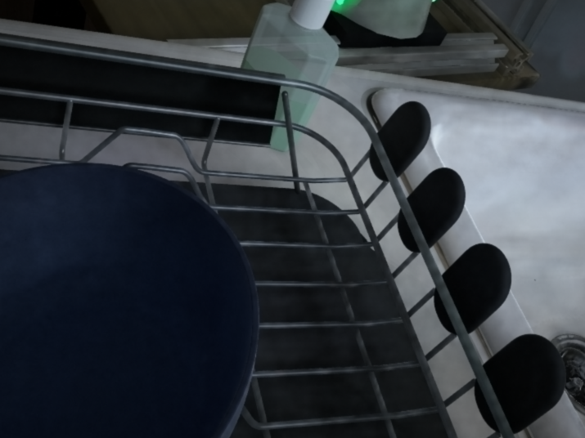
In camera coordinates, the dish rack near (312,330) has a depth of 45.8 cm.
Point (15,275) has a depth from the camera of 34.2 cm.
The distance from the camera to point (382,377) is 45.3 cm.
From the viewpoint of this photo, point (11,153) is 49.8 cm away.
